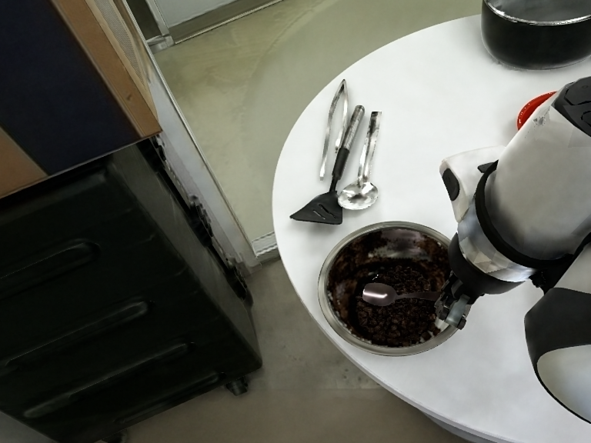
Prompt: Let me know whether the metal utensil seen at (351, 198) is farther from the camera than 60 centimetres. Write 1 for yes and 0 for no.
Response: 1

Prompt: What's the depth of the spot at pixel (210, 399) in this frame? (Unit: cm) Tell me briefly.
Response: I'd estimate 141.5 centimetres.

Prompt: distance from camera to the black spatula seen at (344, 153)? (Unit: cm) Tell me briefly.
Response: About 85.2 centimetres from the camera.

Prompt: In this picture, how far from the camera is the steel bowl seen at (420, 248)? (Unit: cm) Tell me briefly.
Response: I'd say 67.1 centimetres.

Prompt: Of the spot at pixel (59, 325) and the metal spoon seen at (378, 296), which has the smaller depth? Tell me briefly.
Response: The metal spoon seen at (378, 296) is nearer.

